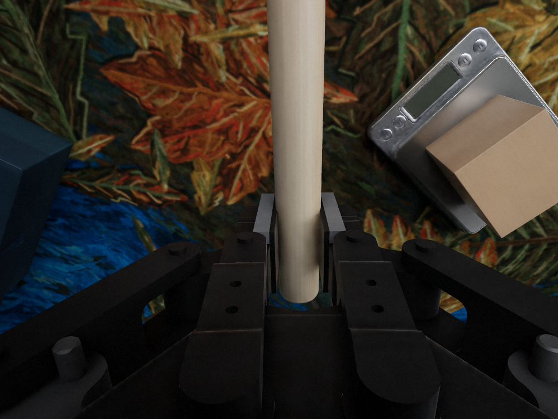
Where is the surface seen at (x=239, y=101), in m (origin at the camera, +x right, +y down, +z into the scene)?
(-0.031, -0.083, 0.311)

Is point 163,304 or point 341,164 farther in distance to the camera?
point 163,304

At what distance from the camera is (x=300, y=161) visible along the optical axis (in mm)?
125

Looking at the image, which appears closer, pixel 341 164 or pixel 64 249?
pixel 341 164

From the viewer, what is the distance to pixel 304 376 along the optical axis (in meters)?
0.07

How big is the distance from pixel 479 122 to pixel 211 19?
199 millimetres

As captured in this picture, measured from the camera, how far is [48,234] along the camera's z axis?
1.187ft

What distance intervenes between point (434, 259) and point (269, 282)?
0.05 meters

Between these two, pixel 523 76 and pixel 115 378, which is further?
pixel 523 76

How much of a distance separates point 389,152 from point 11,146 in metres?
0.27

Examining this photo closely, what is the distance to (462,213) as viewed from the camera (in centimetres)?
32.4

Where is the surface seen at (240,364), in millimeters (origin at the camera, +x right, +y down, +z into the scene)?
(-6, 24, 62)

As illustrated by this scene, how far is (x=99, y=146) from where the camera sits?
328 millimetres

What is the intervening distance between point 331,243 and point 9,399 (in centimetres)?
8.6

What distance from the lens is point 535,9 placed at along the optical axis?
0.28 m

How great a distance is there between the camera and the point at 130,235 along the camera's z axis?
360 mm

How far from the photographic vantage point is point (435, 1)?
11.02 inches
